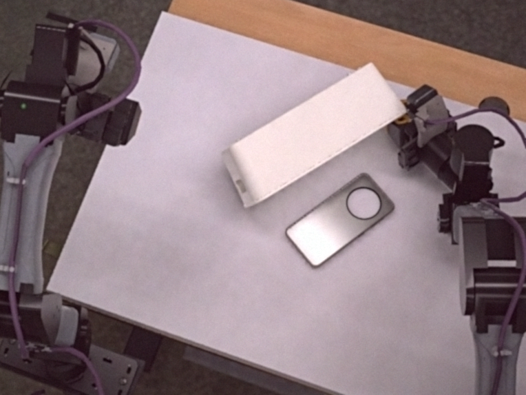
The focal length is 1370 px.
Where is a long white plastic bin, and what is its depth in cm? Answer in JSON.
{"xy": [350, 112], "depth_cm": 202.8}
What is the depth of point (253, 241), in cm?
206.8
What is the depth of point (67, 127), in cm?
156.8
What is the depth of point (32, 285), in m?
1.558
